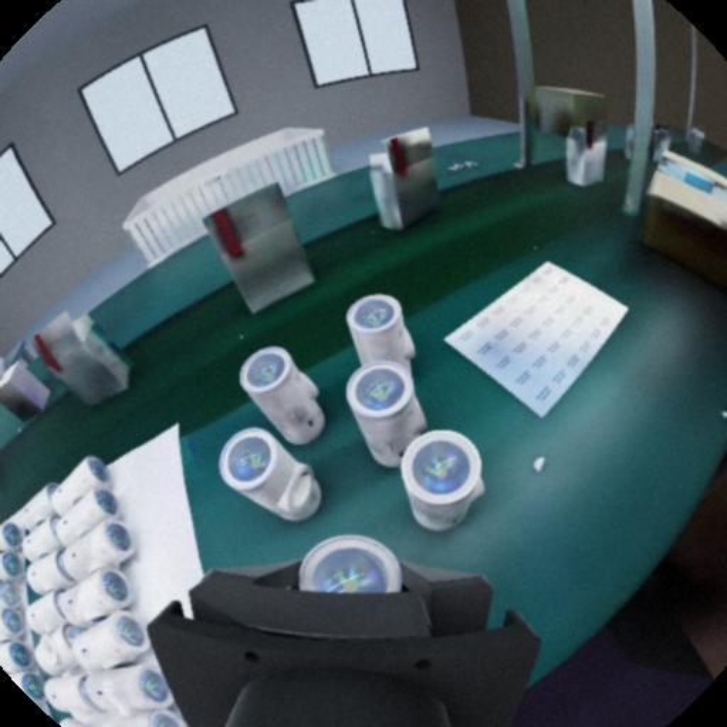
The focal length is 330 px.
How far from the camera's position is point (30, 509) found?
261 millimetres

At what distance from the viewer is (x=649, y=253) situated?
398mm

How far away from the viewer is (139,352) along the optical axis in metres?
0.498

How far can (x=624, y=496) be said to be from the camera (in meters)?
0.210

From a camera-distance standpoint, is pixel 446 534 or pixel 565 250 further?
pixel 565 250

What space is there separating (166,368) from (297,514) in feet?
1.123

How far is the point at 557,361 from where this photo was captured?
31.4cm

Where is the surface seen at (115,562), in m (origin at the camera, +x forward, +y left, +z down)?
(0.235, 0.270, 0.218)

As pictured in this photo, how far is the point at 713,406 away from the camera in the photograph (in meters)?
0.220

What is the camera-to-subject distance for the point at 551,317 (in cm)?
35.3

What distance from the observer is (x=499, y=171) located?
2.256 ft

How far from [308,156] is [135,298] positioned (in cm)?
59.1

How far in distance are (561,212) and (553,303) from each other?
1.009 ft

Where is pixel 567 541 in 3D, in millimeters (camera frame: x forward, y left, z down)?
(205, -169, 148)

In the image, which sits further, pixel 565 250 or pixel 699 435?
pixel 565 250

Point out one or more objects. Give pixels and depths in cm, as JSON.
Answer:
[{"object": "carton", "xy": [87, 348], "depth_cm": 36.3}, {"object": "white slatted structure", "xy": [166, 225], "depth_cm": 70.6}, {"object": "white cylinder", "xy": [384, 402], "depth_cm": 21.6}]

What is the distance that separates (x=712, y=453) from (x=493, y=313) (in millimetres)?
322

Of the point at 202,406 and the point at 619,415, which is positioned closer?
the point at 619,415
